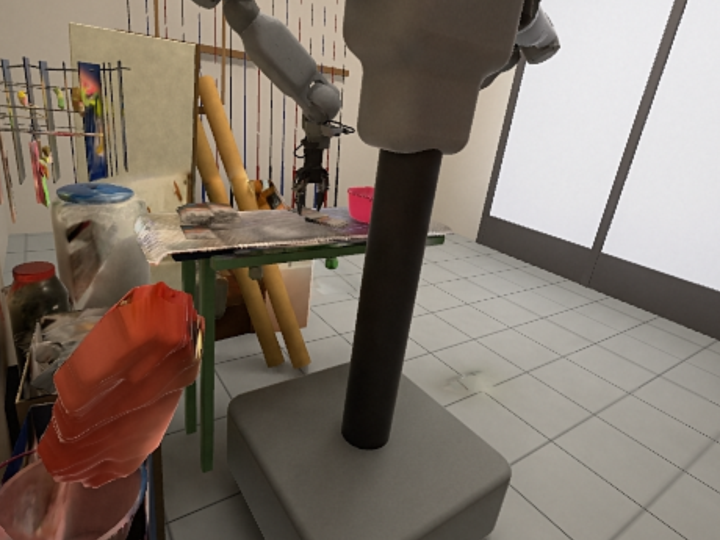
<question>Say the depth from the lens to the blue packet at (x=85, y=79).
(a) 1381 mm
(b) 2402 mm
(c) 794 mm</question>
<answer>(c)</answer>
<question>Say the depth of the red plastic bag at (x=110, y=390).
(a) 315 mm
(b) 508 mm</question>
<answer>(b)</answer>
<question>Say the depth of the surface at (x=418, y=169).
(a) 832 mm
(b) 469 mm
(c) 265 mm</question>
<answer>(a)</answer>
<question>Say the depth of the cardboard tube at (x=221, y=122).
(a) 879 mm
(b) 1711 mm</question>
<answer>(b)</answer>
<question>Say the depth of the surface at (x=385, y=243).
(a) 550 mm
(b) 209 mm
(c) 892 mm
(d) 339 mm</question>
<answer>(c)</answer>
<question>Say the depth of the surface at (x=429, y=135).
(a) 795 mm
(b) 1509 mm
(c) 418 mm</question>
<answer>(a)</answer>
